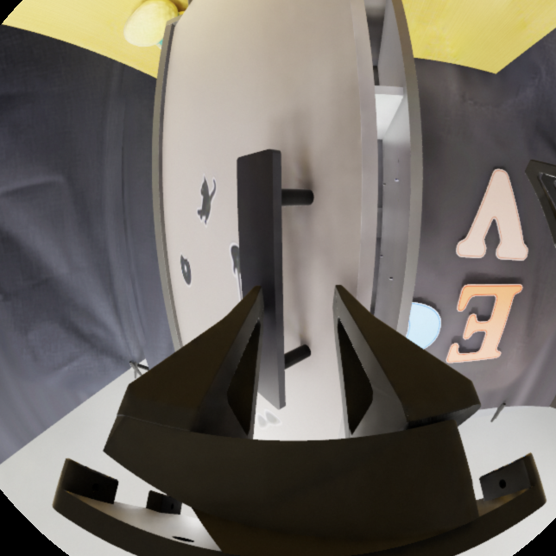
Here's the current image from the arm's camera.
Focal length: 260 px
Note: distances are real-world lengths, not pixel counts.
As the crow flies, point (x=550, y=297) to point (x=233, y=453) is 46.1 inches.
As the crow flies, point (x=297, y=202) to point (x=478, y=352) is 39.6 inches.
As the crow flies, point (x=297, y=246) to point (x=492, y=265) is 33.5 inches.
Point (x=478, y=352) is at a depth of 28.5 inches.
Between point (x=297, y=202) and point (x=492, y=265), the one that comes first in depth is point (x=297, y=202).
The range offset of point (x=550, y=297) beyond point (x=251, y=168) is 18.4 inches.
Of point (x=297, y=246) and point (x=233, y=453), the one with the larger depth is point (x=297, y=246).
